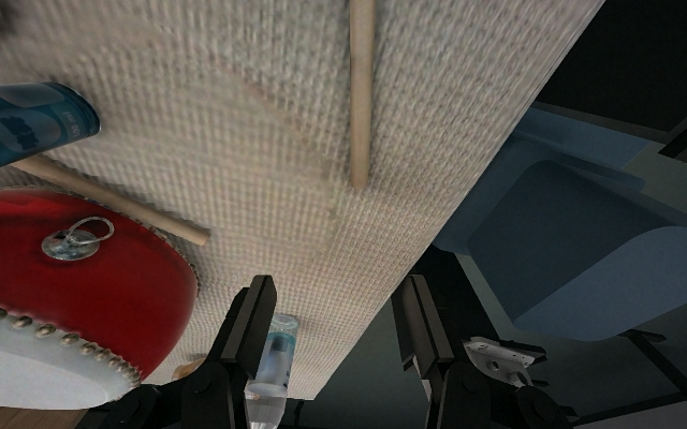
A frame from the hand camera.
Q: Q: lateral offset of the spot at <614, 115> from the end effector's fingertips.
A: Right by 26.8cm.
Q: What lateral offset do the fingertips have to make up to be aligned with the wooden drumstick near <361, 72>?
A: Right by 1.4cm.
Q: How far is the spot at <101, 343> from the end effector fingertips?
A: 21.1cm.
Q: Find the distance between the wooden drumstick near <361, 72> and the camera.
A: 13.9cm.
